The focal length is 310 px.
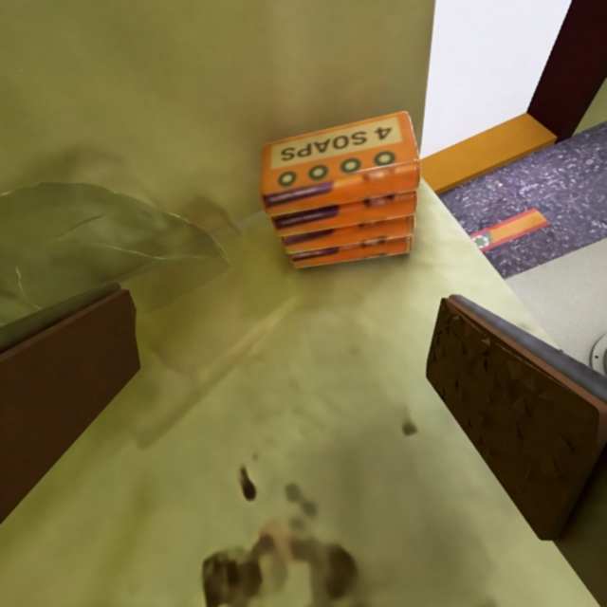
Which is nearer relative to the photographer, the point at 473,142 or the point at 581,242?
the point at 581,242

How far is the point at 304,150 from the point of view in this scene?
0.461ft

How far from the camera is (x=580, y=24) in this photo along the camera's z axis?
103.6 centimetres

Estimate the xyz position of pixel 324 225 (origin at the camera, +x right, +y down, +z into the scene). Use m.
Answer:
(0.010, -0.038, 0.150)

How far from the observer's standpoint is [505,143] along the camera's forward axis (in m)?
1.332

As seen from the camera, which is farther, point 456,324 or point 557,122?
point 557,122

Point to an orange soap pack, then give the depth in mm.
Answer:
(350,193), 132 mm

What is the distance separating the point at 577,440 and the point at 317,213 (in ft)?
0.408

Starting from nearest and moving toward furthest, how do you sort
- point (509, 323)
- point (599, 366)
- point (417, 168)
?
1. point (509, 323)
2. point (417, 168)
3. point (599, 366)

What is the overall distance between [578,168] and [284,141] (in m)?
1.625

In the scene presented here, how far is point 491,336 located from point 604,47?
5.167 ft

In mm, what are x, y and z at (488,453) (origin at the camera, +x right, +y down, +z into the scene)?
(37, 30, 61)

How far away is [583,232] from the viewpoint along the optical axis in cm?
111.9

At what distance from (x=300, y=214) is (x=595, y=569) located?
0.138 m

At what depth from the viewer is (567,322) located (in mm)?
669

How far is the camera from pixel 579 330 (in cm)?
65.8

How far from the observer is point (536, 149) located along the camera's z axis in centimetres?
130.4

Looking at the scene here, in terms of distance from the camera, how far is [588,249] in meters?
0.723
